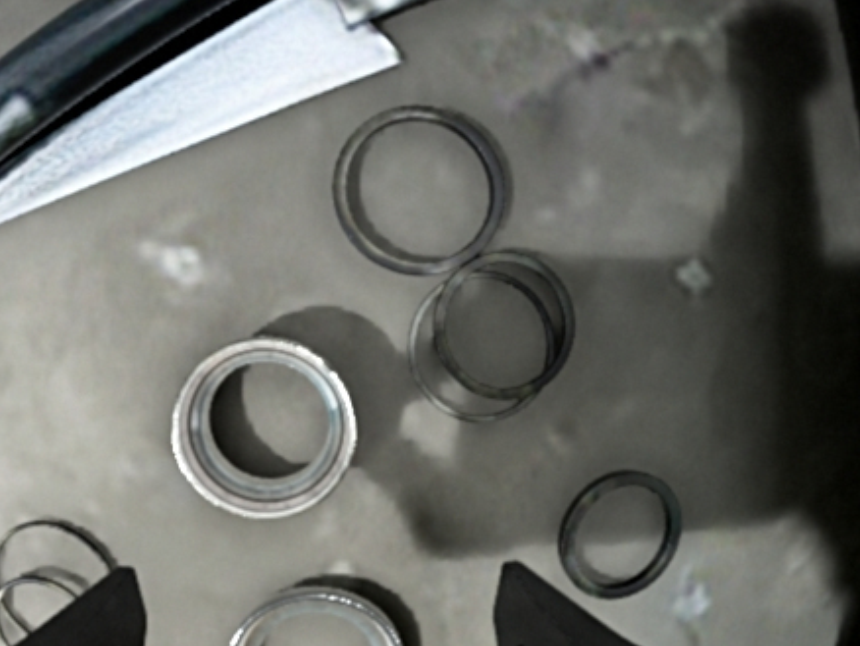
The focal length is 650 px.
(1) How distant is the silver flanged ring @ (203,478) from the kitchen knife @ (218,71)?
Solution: 9.9 centimetres
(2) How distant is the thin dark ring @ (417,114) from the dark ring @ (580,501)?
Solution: 10.7 centimetres
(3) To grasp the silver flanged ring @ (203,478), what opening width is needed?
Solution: 4.2 centimetres
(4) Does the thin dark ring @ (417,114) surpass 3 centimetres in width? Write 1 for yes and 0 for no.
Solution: 1
